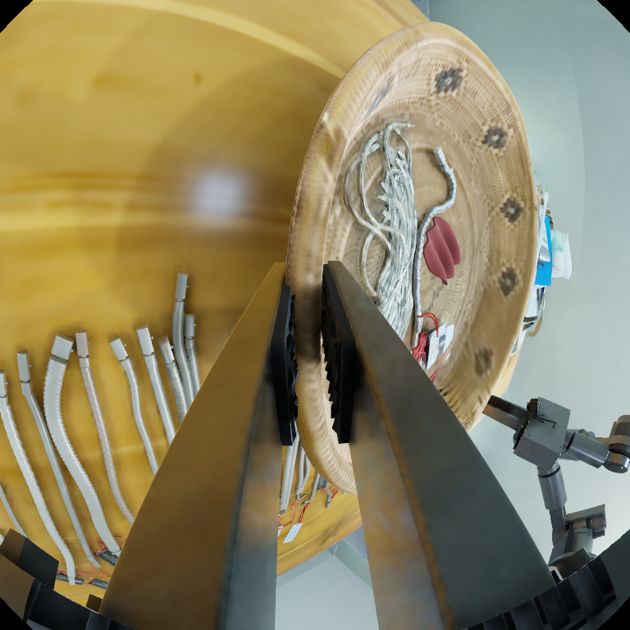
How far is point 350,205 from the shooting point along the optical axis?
12.7 cm

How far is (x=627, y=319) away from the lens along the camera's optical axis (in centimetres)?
66.0

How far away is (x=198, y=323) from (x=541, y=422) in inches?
22.88

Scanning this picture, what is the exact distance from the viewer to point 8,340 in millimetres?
84

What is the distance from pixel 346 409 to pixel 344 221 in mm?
104

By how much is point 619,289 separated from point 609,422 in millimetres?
537

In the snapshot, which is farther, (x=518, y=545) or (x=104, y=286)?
(x=104, y=286)

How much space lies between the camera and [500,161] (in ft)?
0.612

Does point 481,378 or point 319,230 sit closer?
point 319,230

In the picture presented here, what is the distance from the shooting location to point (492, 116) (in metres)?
0.152

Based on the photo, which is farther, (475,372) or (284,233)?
(475,372)

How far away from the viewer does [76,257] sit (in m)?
0.102

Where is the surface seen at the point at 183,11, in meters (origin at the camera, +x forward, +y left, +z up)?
(0.085, 0.073, 0.167)

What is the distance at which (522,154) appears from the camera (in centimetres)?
17.6

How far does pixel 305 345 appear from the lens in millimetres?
72

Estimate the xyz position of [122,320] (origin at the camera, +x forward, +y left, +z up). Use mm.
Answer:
(125, 97, -3)

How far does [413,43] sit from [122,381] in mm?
205

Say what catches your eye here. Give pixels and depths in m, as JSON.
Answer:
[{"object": "dark pinkish-red cloth", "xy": [449, 255], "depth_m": 0.192}, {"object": "silver bracelet", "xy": [14, 444], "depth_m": 0.084}]
